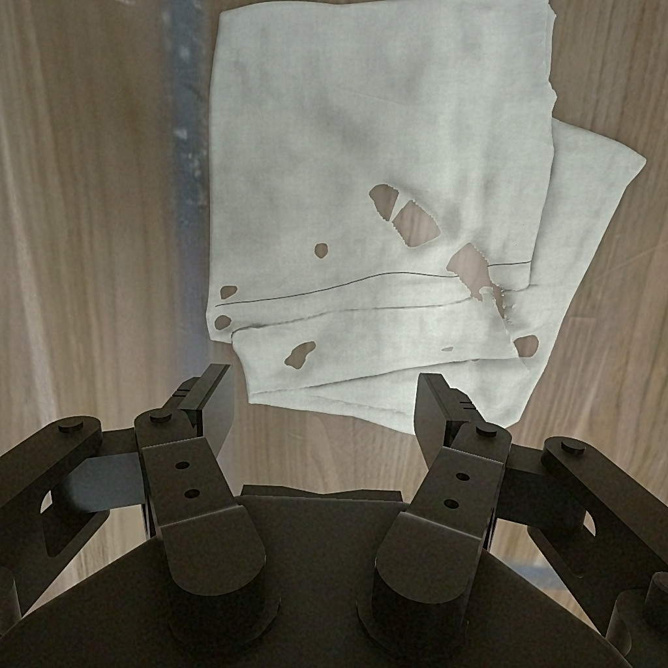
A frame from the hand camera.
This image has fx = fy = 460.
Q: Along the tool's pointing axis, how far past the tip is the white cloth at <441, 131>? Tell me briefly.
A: Approximately 10.6 cm.
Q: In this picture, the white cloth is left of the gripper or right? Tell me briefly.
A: Right, judging by the image.
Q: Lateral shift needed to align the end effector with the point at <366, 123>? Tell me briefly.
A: 2.0 cm right.
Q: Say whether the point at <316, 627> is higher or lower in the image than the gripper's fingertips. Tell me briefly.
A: In the image, the point at <316, 627> appears lower than the gripper's fingertips.
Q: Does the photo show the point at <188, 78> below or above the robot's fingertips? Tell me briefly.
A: In the photo, the point at <188, 78> is above the robot's fingertips.
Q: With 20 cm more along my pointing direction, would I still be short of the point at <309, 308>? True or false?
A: False.
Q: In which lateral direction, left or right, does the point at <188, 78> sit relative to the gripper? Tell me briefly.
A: Should be left.
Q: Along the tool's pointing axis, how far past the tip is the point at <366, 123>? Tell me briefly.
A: 10.7 cm from the fingertips.
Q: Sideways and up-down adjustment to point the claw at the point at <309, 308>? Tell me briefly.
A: About 1.1 cm left and 0.2 cm up.
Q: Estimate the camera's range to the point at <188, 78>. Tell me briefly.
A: Somewhere near 23.3 cm.
